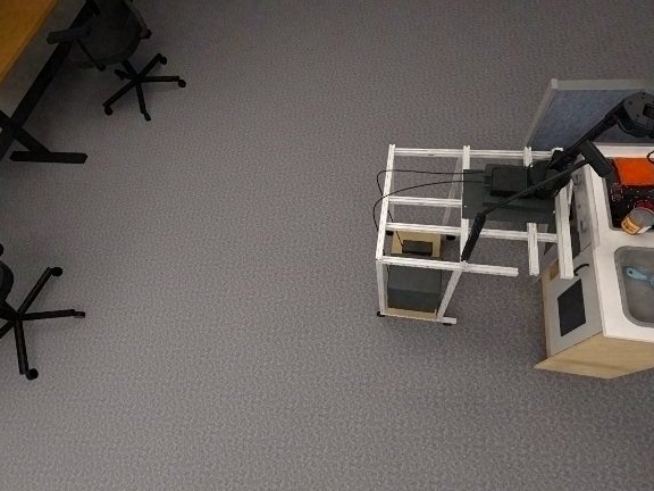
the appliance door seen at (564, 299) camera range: 4.6 ft
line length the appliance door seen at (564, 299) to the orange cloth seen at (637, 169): 1.6 ft
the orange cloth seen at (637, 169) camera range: 4.2 ft
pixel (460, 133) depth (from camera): 7.4 ft
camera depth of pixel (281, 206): 7.3 ft
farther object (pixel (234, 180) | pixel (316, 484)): pixel (234, 180)
